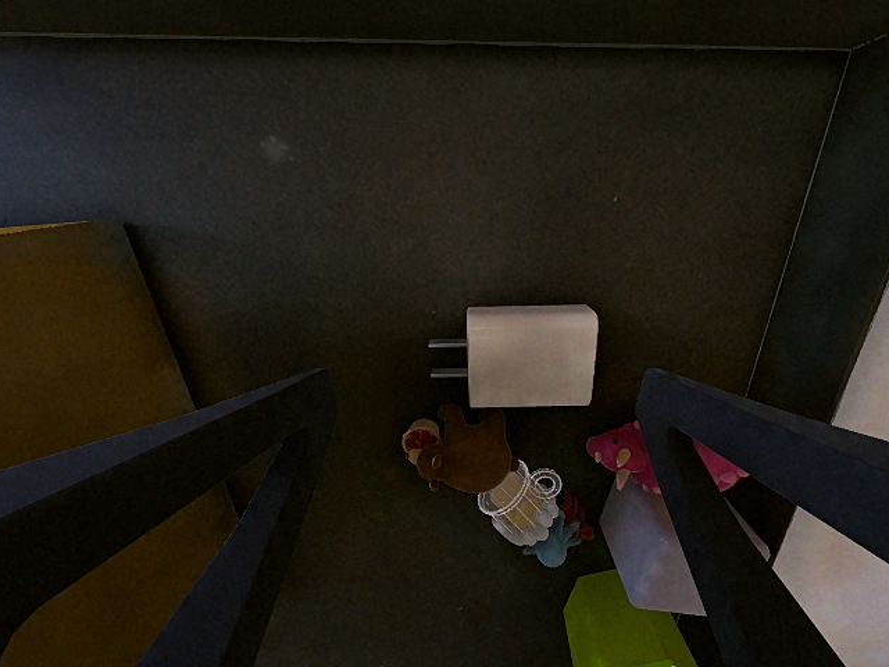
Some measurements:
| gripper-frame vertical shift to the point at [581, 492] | 0.086 m down. |
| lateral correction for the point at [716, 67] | Right. |
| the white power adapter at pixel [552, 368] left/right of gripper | Right. |
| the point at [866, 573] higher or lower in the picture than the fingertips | Lower. |
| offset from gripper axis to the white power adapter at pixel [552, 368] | 0.023 m right, 0.012 m down. |
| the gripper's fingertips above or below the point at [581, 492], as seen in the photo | Above. |
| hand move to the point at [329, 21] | 0.042 m left, 0.084 m up, 0.050 m forward. |
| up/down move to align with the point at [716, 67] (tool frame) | 0.076 m up. |
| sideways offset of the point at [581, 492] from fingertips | 0.045 m right. |
